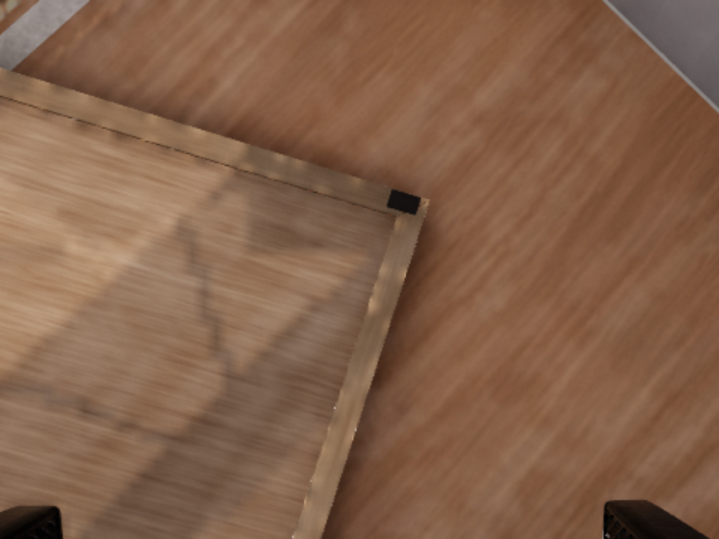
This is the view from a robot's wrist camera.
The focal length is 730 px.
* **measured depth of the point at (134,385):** 23 cm
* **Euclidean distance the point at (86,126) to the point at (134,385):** 9 cm
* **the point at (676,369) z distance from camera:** 26 cm
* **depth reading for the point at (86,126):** 24 cm
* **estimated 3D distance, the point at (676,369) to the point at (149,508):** 19 cm
